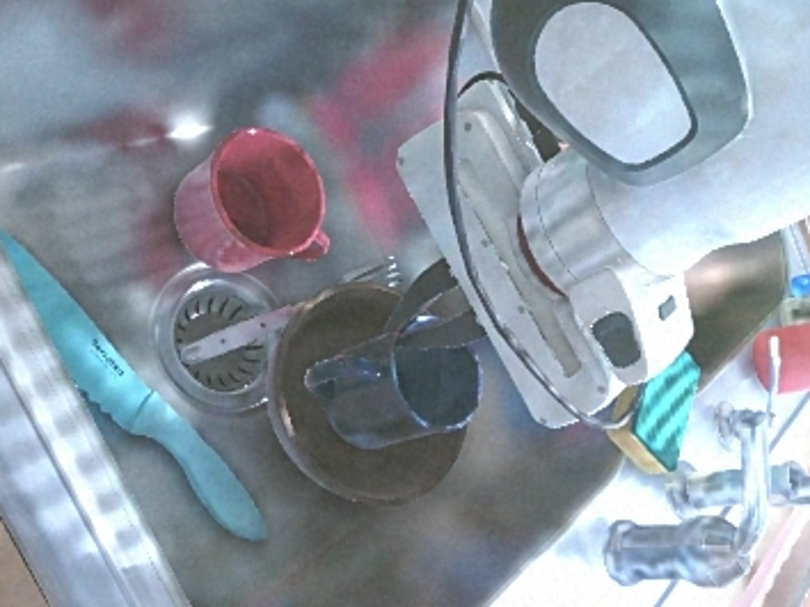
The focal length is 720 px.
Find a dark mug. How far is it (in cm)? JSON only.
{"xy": [399, 404], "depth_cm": 49.8}
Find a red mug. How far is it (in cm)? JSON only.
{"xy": [225, 223], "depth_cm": 48.0}
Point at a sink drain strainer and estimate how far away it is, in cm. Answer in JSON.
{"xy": [168, 351], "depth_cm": 51.9}
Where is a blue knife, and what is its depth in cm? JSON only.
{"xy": [140, 404], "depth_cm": 48.3}
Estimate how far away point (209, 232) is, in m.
0.504
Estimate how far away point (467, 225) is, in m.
0.431
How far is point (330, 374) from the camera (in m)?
0.493
